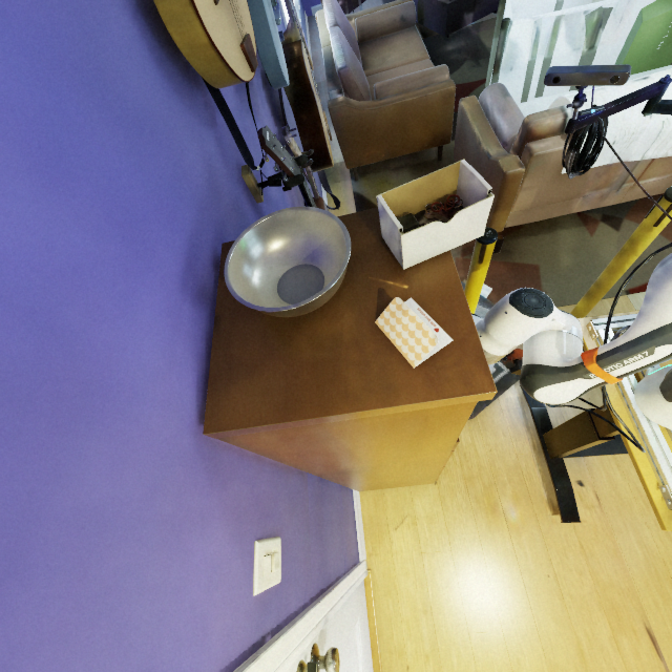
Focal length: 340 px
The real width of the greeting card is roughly 3.7 inches.
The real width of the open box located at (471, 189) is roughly 4.6 inches.
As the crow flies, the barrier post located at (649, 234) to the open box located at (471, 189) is 41.3 inches.
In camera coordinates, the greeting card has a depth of 18.3 inches.
